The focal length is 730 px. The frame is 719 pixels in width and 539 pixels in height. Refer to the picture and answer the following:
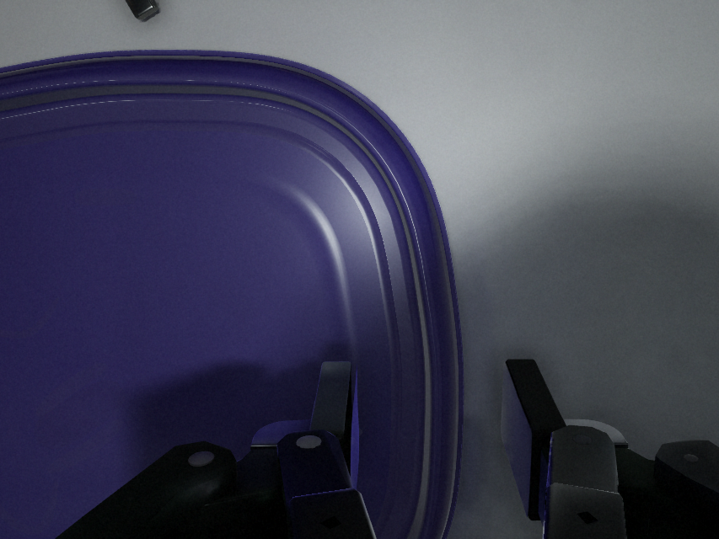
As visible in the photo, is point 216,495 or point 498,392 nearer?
point 216,495

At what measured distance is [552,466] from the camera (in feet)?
0.41

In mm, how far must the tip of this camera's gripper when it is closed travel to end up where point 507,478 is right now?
42

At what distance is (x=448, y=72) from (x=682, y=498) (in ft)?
0.39

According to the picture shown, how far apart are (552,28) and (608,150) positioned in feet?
0.12

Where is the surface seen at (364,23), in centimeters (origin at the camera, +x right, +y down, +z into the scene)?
(0.1, -6.4, 18.9)

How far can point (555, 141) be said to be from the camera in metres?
0.19

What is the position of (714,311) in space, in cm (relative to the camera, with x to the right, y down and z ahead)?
(9.6, 1.1, 19.5)

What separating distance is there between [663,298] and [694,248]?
0.02 metres

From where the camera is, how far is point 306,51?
191 mm

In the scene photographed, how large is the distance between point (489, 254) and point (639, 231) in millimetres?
41

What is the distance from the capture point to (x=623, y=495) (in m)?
0.13

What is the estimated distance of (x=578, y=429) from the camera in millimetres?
138

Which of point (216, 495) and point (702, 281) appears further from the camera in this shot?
point (702, 281)

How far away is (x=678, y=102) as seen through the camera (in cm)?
18.8

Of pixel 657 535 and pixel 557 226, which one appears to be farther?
pixel 557 226

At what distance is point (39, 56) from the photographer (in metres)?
0.19

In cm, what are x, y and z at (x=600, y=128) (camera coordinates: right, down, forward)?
(6.4, -3.7, 19.0)

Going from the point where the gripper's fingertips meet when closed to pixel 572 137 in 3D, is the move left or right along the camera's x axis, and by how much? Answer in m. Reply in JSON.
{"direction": "right", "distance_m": 0.038}

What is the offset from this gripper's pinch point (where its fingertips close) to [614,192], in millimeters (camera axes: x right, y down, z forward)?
(50, -52, 10)

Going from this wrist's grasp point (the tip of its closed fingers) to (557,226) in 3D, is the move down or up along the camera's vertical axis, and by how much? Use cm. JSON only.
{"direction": "up", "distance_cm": 4.3}

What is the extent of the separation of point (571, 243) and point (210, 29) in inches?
4.36

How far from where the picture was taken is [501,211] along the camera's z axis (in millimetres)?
194

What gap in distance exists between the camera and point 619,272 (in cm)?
19.5
